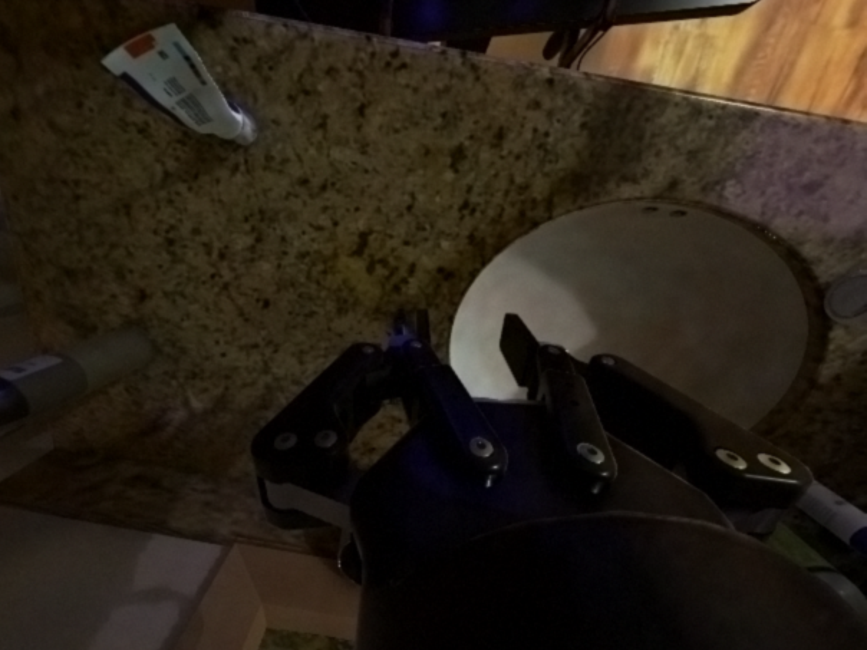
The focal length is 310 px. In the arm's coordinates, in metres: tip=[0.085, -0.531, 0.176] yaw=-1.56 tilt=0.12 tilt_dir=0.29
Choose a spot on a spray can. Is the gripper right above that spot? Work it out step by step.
Spray can: at (43, 388)
Going straight down, the gripper lands at: (443, 271)
Gap right in the image ≈ -0.355 m
Gap up in the image ≈ -0.104 m
Image right, in the arm's axes = (cos(yaw), sin(yaw)) = (cos(-1.56), sin(-1.56)) = (0.011, -1.000)
Image up, in the arm's axes = (-sin(yaw), cos(yaw)) = (1.000, 0.011)
Move = gap right × image right + gap up × image up = -0.355 × (0.011, -1.000) + (-0.104) × (1.000, 0.011) = (-0.108, 0.354) m
Goal = tip + move = (0.085, -0.531) + (-0.108, 0.354) = (-0.023, -0.177) m
Length of the move = √((-0.108)² + 0.354²) = 0.370 m
Lined up (within 0.02 m)? 0.370 ≥ 0.02, so no
